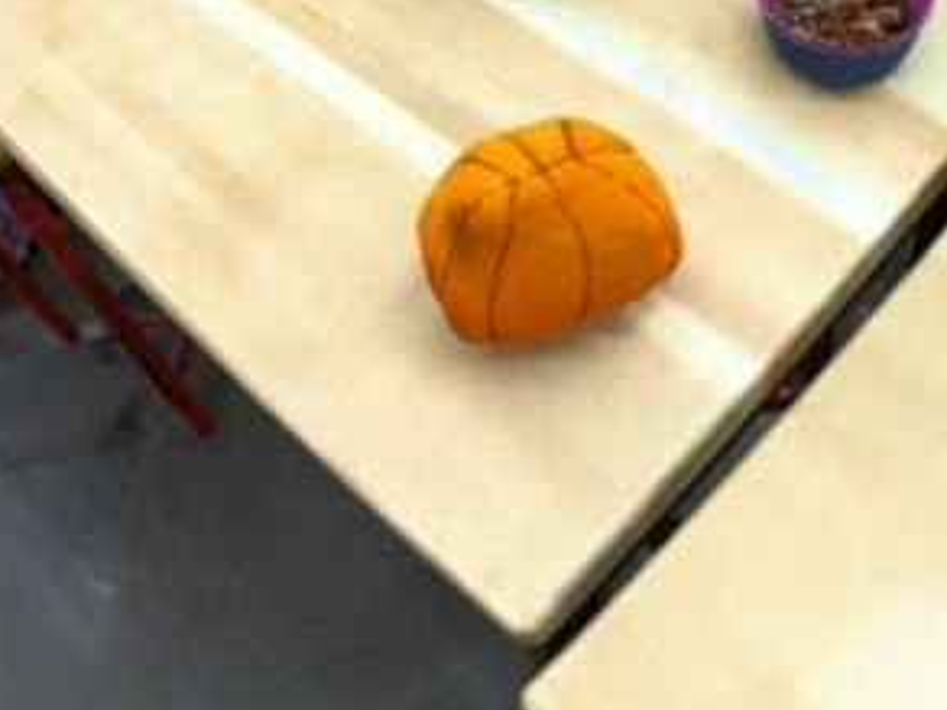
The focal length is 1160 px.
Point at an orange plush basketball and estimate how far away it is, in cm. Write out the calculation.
Location: (569, 215)
Opposite edges: (421, 271), (664, 183)
Size in pixels = sqrt((664 - 421)^2 + (271 - 183)^2) = 258 px
Real size ≈ 13.8 cm
Distance from the camera = focal length * real size / size in pixels = 1160 * 13.8 / 258 = 62.0 cm
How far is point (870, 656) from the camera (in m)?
0.563
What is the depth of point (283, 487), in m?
1.722
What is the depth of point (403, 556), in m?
1.643
